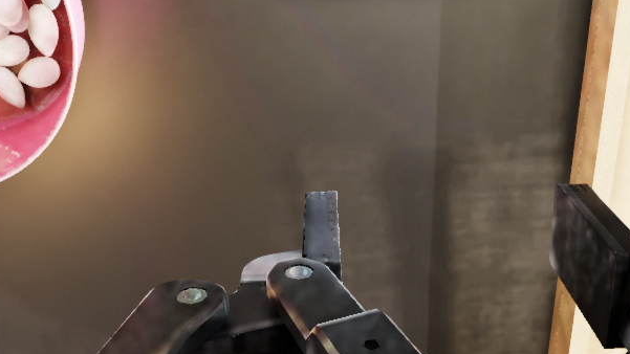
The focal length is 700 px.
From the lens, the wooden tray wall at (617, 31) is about 10.2 inches away.
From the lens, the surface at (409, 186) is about 12.2 inches away.
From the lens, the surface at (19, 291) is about 13.1 inches away.
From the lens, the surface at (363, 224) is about 12.5 inches away.
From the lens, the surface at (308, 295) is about 4.5 inches away.
